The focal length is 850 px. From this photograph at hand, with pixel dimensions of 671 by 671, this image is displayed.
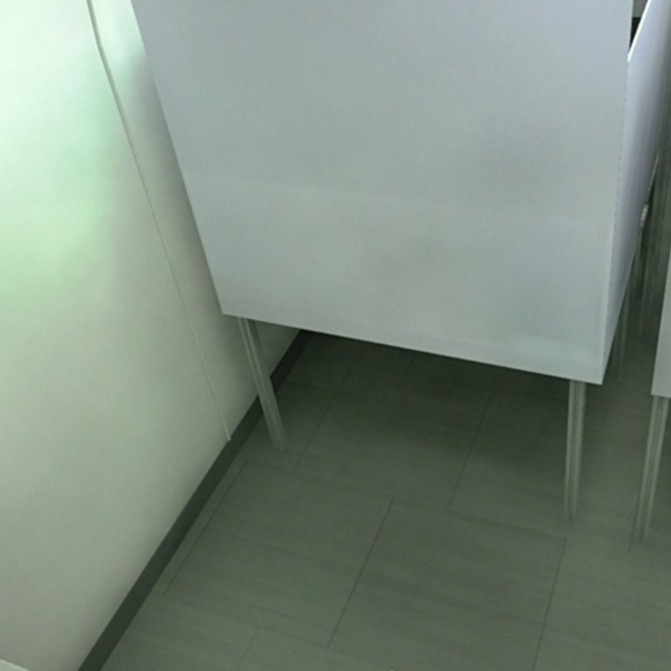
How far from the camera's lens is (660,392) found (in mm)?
2251

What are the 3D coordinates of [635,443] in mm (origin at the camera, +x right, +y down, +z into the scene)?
(1073, 386, 3023)

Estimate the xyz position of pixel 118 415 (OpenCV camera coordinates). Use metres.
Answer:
(-0.650, 0.241, 2.551)

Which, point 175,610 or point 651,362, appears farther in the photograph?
point 651,362

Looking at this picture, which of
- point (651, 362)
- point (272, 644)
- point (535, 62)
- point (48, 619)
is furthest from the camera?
point (651, 362)

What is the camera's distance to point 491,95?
1.898 meters

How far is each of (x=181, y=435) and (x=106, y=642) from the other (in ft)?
2.242

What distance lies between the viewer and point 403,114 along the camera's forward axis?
2.027 meters

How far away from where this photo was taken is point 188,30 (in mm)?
2127

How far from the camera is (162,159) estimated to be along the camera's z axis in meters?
2.546

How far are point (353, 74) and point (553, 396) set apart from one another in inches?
67.10

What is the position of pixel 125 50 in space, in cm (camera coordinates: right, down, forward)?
(-57.4, -77.8, 231.5)

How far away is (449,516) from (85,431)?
1249 millimetres

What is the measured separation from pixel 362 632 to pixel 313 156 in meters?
1.449

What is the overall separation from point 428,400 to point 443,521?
0.582m

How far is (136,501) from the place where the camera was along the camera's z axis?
8.887 feet

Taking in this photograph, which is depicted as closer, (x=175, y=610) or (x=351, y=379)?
(x=175, y=610)

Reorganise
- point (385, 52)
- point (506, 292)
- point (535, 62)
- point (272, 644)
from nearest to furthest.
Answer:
point (535, 62) → point (385, 52) → point (506, 292) → point (272, 644)

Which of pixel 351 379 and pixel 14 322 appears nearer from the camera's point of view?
pixel 14 322

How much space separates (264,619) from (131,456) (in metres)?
0.670

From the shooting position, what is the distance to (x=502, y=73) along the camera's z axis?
185.4 centimetres

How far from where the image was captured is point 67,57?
2.121 meters

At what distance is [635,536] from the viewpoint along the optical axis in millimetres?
2693
